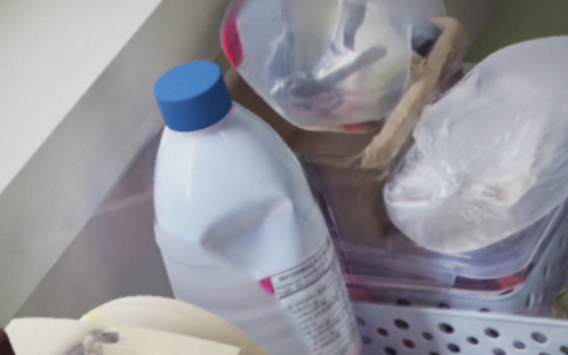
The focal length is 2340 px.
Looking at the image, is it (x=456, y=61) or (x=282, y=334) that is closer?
(x=282, y=334)

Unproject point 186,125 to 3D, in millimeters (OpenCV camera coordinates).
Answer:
(-47, -25, 1129)

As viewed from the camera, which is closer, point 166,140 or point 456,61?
point 166,140

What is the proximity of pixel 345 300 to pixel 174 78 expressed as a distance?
152 mm

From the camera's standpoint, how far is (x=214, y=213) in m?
1.137

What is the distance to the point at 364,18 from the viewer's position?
1.272 metres

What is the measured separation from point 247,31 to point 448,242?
181 mm

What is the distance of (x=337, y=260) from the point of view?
3.928 feet

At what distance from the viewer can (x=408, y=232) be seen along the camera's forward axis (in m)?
1.192

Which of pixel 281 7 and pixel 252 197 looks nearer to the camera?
pixel 252 197

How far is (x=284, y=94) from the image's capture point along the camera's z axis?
4.014 feet

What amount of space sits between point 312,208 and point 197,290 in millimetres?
70

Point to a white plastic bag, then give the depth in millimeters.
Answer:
(530,144), 1181 millimeters

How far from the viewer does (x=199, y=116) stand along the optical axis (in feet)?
3.694

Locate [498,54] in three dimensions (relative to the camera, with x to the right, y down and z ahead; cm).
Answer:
(11.4, -6.6, 124.3)

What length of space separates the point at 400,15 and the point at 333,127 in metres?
0.095

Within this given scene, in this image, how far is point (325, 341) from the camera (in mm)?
1186

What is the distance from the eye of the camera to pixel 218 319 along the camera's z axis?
3.033 feet
